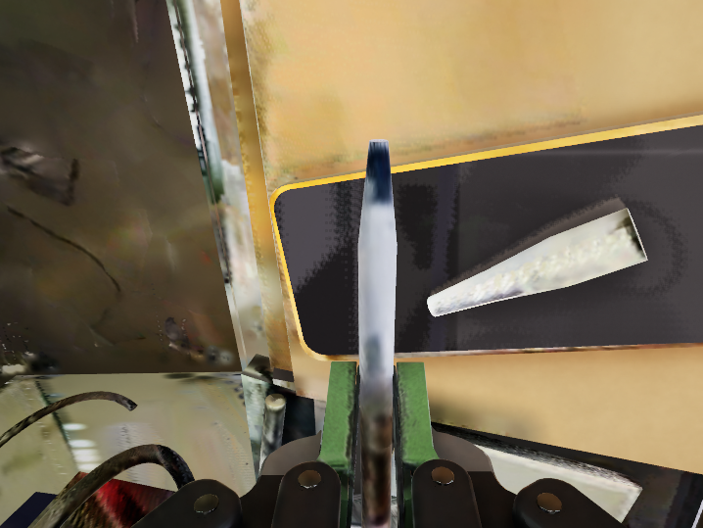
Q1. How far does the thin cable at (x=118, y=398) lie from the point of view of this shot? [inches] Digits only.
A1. 15.6

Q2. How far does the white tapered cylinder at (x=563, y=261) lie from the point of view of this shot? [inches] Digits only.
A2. 6.4

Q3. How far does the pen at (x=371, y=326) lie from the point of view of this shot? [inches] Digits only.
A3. 4.9

